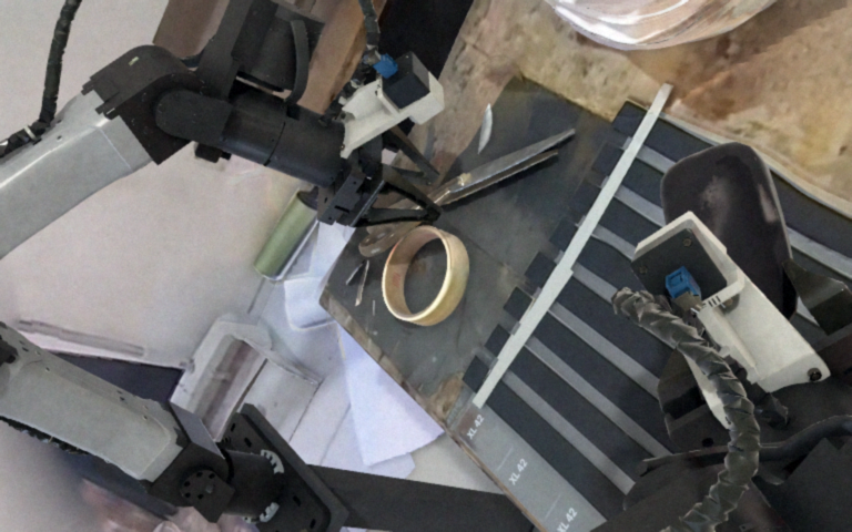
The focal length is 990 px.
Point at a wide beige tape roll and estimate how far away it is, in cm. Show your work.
Pixel: (456, 267)
Opposite edges: (410, 321), (441, 229)
Apparent size = √((441 - 410)² + (321 - 229)²) = 97 px
Real size ≈ 8.9 cm
Depth = focal length · real size / apparent size = 990 · 8.9 / 97 = 90.8 cm
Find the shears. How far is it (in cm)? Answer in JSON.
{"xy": [505, 164], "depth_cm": 88.7}
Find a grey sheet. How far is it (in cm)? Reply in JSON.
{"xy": [480, 423], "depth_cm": 84.5}
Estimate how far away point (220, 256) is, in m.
1.773
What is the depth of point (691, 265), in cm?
40.6
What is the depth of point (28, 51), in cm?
143.5
